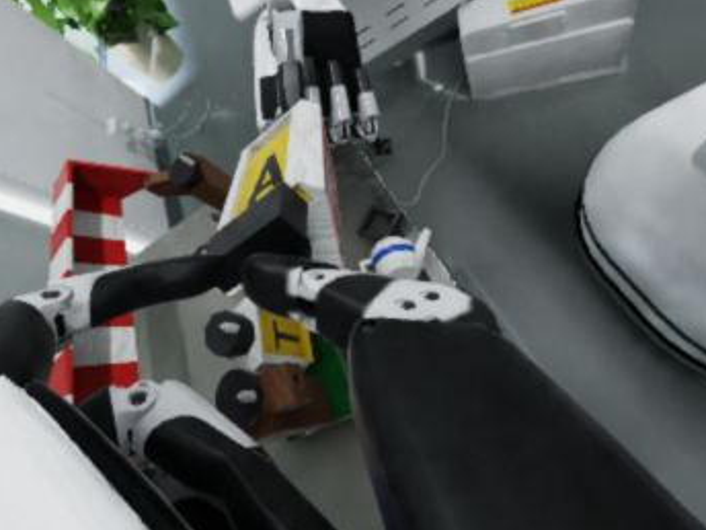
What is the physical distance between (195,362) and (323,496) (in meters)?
0.173

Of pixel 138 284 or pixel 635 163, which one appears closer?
pixel 138 284

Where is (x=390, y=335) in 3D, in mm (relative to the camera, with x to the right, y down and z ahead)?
(5, 11, 77)

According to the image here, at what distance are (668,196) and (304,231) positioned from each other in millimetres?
818

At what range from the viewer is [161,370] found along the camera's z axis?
441 millimetres

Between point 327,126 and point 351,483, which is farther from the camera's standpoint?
point 351,483

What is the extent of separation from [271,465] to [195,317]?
0.408 metres

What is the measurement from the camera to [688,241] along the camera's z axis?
29.12 inches

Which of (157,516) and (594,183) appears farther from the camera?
(594,183)

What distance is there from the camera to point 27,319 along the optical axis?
0.206 ft

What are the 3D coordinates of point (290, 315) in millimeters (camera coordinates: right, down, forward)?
(-18, 12, 103)

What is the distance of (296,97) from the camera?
18.1 centimetres

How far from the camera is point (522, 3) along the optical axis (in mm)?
926

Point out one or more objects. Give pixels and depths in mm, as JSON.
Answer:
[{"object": "teapot", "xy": [409, 266], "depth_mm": 344}]

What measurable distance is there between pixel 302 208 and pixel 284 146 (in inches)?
2.04

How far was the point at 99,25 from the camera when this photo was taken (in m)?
1.335

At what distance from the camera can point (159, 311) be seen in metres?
0.461

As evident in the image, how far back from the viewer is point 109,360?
0.278m
